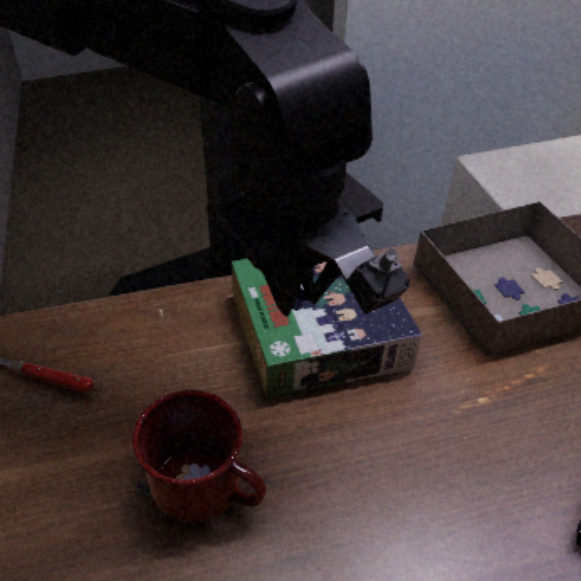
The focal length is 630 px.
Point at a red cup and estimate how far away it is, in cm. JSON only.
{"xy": [168, 434], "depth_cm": 58.1}
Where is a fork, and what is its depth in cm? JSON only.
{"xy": [51, 376], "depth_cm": 66.7}
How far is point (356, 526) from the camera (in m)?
0.542
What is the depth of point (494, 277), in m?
0.734
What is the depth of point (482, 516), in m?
0.539
